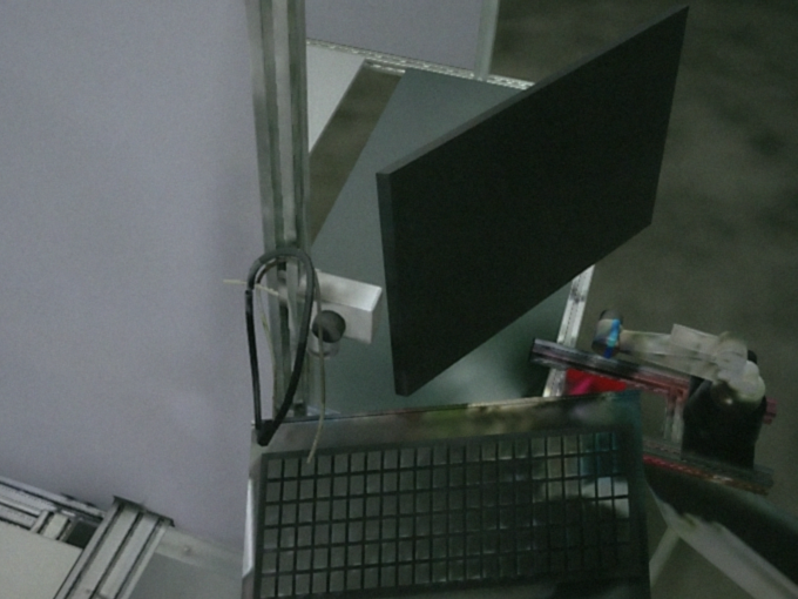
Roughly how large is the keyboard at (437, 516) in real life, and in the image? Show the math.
Actual size ≈ 34.8 cm
Opposite edges: (257, 531), (637, 500)
Apparent size = √((637 - 257)² + (531 - 500)²) = 381 px
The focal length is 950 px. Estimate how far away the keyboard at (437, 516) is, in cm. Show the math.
Distance from the camera = focal length × actual size / apparent size = 950 × 34.8 / 381 = 86.8 cm
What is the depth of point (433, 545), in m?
0.86
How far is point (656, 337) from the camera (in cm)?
131.1
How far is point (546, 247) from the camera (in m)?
0.84
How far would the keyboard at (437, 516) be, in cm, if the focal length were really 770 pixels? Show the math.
Distance from the camera = focal length × actual size / apparent size = 770 × 34.8 / 381 = 70.3 cm
